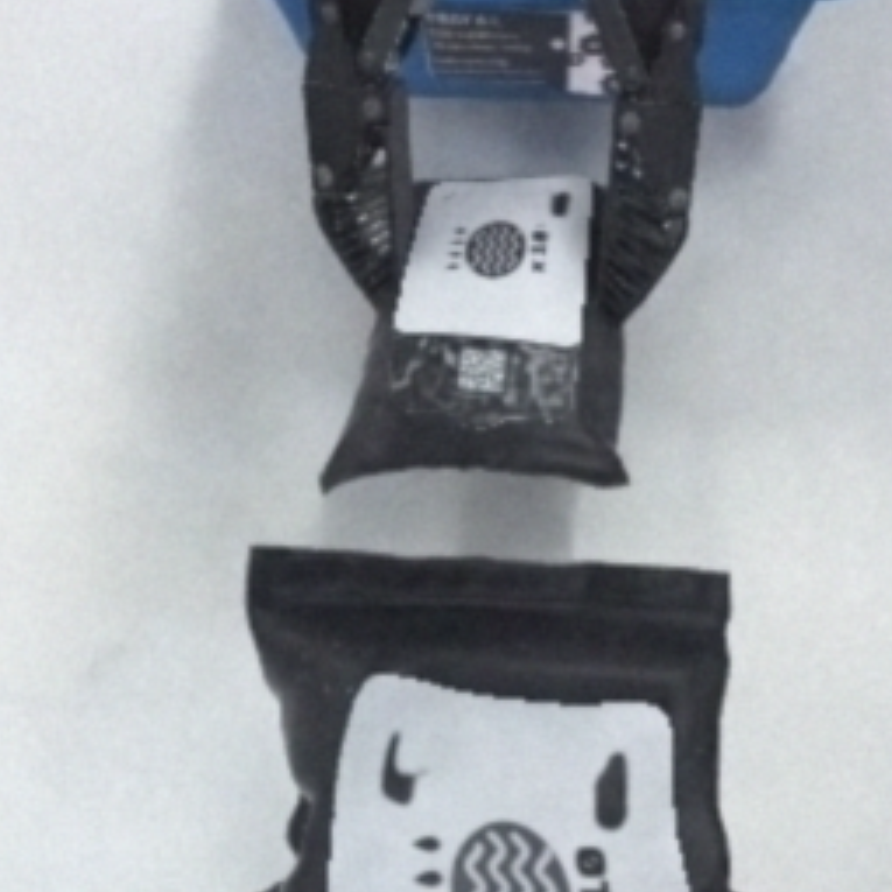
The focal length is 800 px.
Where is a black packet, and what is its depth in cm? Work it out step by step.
Position in the image: (529, 372)
Edges: (368, 337), (625, 331)
Size in the image = √((625 − 368)² + (337 − 331)²) = 257 px
Real size ≈ 8.0 cm
Distance = focal length × real size / size in the image = 800 × 8.0 / 257 = 24.9 cm
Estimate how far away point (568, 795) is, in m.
0.129
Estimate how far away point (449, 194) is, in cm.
26.3
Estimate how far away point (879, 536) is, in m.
0.268
